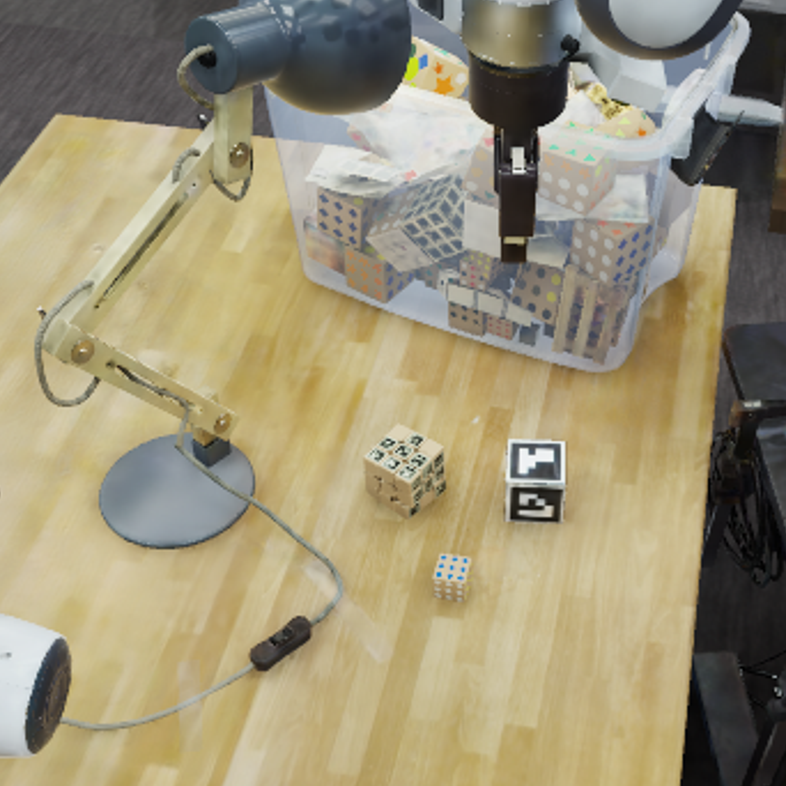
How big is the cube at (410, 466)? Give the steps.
Physical size: about 8.3 cm
Endpoints: (377, 500), (436, 441)
Size in pixels = sqrt((436 - 377)^2 + (500 - 441)^2) = 83 px
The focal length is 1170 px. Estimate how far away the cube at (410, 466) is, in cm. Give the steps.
Depth = focal length * physical size / size in pixels = 1170 * 8.3 / 83 = 117.0 cm
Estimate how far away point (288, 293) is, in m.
1.34
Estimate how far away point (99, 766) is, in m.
0.95
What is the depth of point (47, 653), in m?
0.67
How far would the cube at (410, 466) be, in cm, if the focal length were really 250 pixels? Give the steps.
Depth = focal length * physical size / size in pixels = 250 * 8.3 / 83 = 25.0 cm
